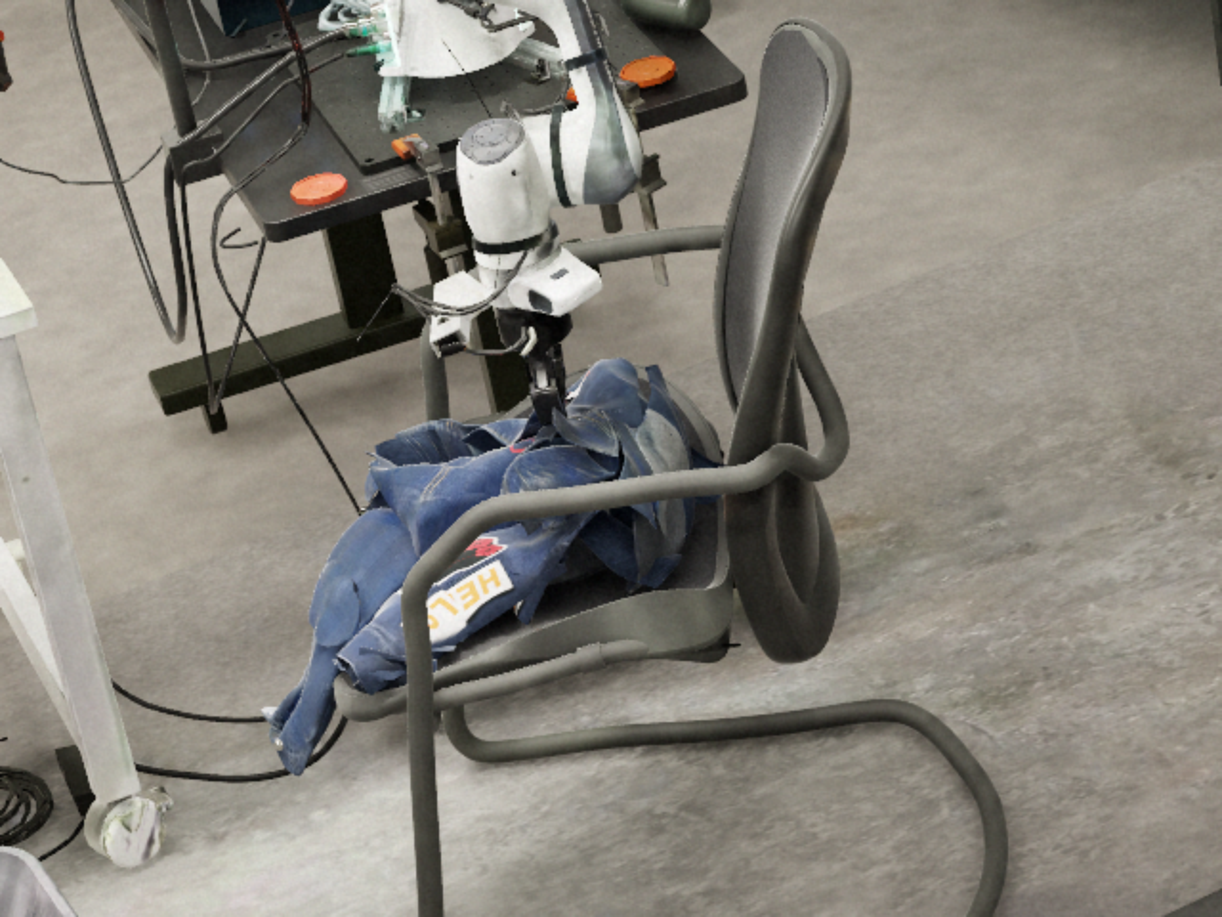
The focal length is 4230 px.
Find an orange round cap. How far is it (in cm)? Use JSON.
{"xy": [644, 71], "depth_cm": 478.3}
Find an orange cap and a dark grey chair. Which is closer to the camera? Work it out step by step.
Orange cap: at (310, 191), depth: about 469.3 cm
Dark grey chair: at (778, 237), depth: about 423.4 cm
Compare the depths: 423.4 < 469.3
Closer: dark grey chair
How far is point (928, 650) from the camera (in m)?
5.05
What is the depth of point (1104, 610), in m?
5.05
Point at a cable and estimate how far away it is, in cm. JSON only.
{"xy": [182, 277], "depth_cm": 494.2}
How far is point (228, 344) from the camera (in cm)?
611.3
